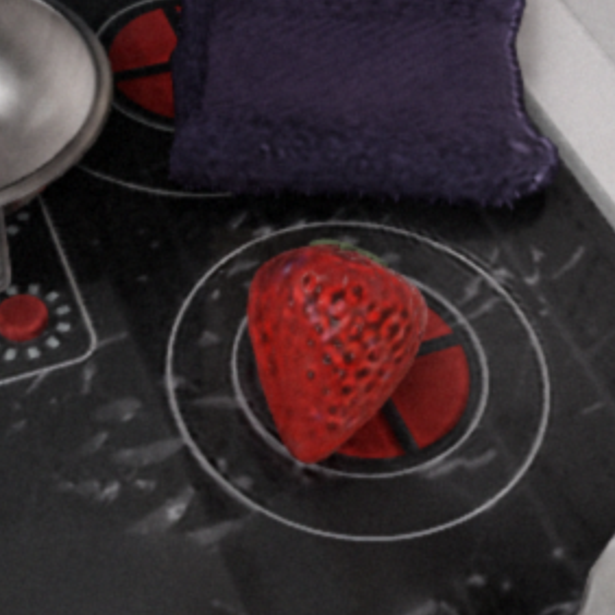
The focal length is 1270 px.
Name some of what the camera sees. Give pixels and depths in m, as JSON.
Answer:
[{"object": "strawberry", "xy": [323, 356], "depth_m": 0.269}, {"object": "purple cloth", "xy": [445, 125], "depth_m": 0.338}]

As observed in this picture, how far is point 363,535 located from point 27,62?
15.6cm

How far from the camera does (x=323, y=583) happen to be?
0.269 metres

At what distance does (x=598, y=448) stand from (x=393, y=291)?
6.6cm

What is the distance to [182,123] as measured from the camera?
0.337 meters

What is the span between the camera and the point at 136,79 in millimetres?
356

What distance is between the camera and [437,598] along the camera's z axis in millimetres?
270

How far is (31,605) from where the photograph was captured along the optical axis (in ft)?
0.853

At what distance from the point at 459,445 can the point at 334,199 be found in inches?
3.12

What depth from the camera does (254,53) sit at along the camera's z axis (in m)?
0.348

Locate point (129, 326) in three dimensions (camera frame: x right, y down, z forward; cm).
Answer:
(-4.2, 0.4, 30.4)

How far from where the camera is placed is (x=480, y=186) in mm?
330

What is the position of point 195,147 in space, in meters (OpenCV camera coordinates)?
(-0.029, -0.041, 0.322)

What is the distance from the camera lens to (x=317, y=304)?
269 millimetres
